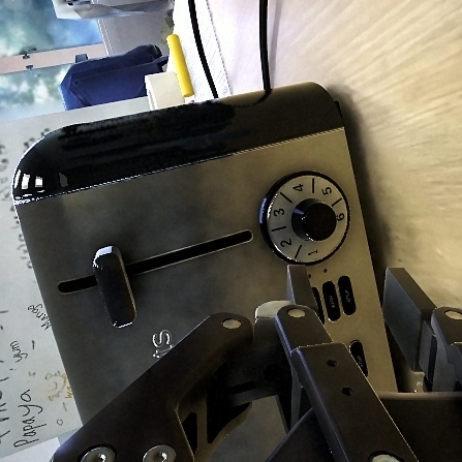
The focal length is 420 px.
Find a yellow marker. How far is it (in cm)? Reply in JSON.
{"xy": [177, 55], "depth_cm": 65.1}
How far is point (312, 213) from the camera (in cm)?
20.9
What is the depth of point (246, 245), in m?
0.22
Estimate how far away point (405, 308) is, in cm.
14.2
